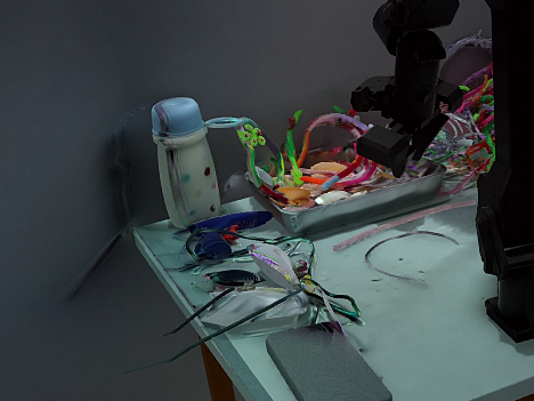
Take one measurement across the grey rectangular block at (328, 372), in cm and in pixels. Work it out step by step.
Actual size ≈ 8.3 cm
Edge pixels: (293, 395), (360, 354)
Size in the image = √((360 - 293)² + (395 - 354)²) = 79 px
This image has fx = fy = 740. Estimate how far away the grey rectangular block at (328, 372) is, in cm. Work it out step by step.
Distance from the camera = focal length · actual size / size in the image = 740 · 8.3 / 79 = 77.7 cm
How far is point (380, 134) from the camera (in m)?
0.983
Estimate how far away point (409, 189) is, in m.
1.058
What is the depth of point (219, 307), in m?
0.866
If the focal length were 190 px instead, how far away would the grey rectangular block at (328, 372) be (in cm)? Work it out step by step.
Distance from the camera = focal length · actual size / size in the image = 190 · 8.3 / 79 = 20.0 cm
